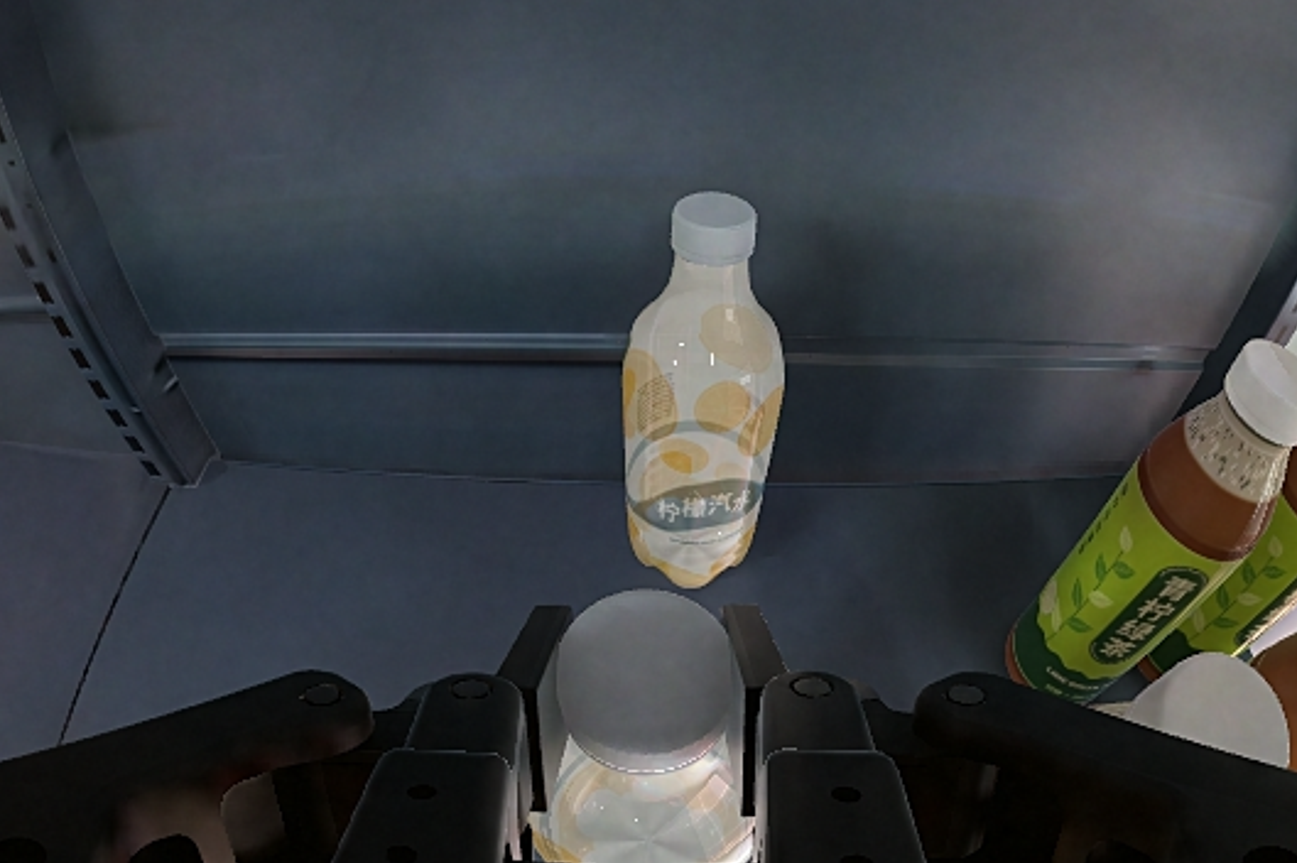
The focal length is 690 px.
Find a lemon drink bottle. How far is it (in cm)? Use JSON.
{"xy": [717, 457], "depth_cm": 27.4}
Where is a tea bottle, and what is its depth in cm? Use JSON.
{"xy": [1084, 643], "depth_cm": 25.0}
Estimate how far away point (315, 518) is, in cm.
38.0
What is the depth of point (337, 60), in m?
0.246
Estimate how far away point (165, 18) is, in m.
0.222
